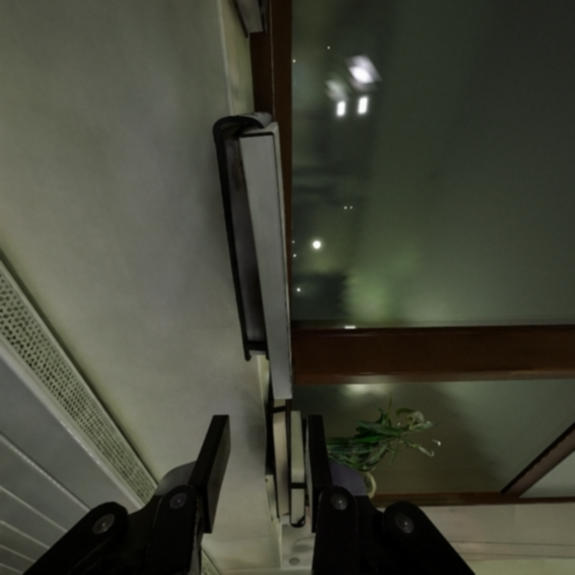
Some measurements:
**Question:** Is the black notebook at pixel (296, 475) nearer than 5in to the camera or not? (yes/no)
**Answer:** No

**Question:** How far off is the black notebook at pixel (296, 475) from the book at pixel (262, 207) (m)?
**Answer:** Around 0.287m, point to point.

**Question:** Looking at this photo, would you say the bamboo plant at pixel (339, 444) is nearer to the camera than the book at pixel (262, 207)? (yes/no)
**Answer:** No

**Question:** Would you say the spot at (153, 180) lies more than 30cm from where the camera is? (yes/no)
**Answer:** No

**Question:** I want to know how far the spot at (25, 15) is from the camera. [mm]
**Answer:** Its depth is about 128mm.

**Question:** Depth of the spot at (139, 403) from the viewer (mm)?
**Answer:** 303mm.

